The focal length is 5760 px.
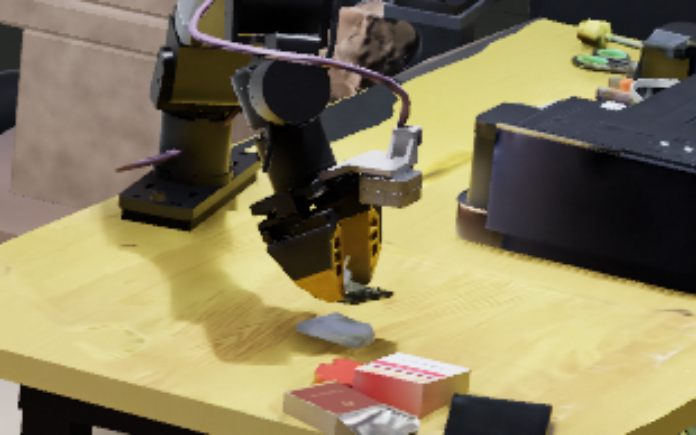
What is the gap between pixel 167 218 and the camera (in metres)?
4.959

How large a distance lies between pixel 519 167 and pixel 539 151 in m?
0.025

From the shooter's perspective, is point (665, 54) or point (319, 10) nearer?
point (319, 10)

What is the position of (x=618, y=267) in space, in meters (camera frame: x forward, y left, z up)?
(4.940, -0.232, -0.043)

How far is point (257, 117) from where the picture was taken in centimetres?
467.5

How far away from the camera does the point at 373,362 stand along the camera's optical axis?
15.032 ft

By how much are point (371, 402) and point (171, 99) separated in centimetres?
55.1

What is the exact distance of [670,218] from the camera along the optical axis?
489.7cm

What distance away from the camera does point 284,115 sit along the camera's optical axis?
459.6 centimetres

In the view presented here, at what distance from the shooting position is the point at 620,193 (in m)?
4.913

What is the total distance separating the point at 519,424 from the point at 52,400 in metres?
0.431

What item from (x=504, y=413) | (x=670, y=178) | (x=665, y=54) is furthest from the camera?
(x=665, y=54)

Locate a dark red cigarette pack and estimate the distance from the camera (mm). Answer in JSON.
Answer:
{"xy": [324, 409], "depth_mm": 4485}

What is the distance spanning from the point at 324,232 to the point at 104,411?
244 mm

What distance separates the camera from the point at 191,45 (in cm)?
494.6

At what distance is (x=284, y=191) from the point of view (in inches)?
184.23

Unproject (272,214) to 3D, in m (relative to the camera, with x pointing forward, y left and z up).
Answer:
(4.691, 0.061, 0.003)

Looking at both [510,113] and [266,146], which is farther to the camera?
[510,113]
